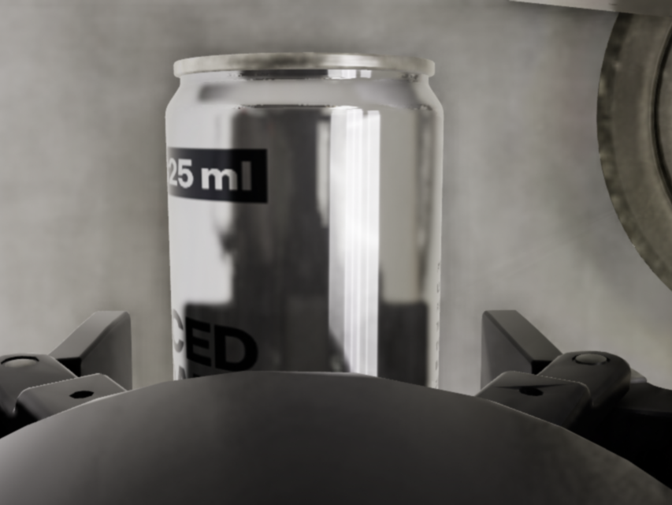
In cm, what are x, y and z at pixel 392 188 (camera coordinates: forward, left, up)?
(14.7, -1.0, 1.1)

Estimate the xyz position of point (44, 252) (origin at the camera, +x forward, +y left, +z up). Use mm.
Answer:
(207, 75, 0)

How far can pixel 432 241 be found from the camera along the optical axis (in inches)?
6.24

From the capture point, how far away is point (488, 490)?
33mm

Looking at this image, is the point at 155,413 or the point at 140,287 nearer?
the point at 155,413

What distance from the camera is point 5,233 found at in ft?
0.68

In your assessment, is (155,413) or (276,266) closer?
(155,413)

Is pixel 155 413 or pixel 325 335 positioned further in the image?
pixel 325 335

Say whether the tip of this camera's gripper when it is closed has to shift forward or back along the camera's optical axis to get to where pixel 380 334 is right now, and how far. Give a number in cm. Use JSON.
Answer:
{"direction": "back", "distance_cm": 3.0}

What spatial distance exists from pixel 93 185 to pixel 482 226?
97mm

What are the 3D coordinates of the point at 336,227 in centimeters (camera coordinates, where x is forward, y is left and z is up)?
(14.3, 0.0, 0.4)

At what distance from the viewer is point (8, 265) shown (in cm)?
20.9

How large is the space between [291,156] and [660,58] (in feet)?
0.32

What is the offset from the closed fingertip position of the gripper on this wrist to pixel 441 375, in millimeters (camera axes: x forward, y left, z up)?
(24, -32, -9)

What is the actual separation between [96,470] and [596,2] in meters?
0.14

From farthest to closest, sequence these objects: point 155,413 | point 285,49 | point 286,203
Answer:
point 285,49, point 286,203, point 155,413

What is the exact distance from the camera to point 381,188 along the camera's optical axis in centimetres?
14.5

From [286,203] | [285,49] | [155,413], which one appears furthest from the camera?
[285,49]

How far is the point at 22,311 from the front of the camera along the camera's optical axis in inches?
8.29

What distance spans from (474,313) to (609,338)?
0.03 metres

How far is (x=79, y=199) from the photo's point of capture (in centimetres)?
20.4

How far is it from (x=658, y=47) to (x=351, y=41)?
7.0cm

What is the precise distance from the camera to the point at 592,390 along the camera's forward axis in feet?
0.37

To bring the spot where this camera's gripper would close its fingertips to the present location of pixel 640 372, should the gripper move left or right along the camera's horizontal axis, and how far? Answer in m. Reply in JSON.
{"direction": "right", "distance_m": 0.080}

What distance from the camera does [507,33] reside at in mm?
188

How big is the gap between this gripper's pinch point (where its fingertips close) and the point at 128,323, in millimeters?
40

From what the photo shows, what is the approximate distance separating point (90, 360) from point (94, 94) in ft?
0.28
